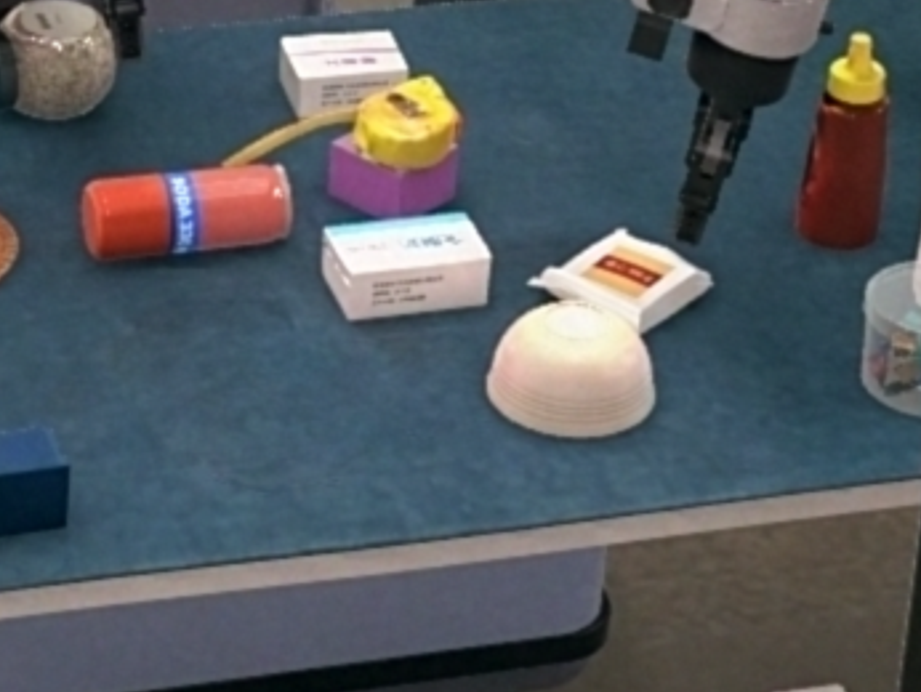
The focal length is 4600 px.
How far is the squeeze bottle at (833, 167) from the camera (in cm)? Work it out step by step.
True size ≈ 6.1 cm
Edges: (803, 163), (886, 175)
Apparent size = √((886 − 803)² + (175 − 163)²) = 84 px
Distance = focal length × true size ÷ apparent size = 4600 × 6.1 ÷ 84 = 334.0 cm
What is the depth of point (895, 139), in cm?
353.3
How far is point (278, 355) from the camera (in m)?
3.22
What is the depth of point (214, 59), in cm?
358.8
